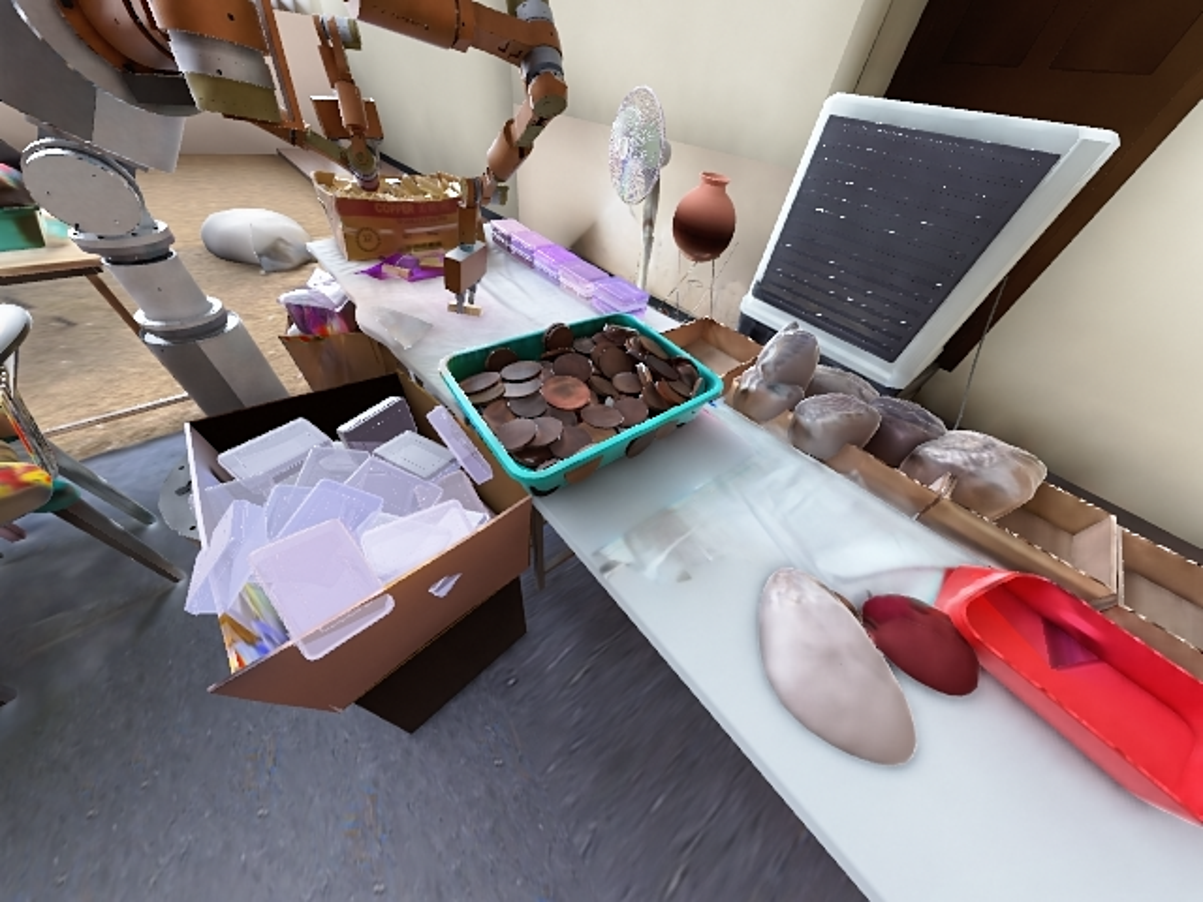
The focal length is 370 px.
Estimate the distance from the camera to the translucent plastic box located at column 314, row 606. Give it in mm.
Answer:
444 millimeters
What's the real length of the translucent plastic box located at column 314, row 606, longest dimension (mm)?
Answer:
152 millimeters
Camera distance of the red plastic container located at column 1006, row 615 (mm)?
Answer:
559 millimeters
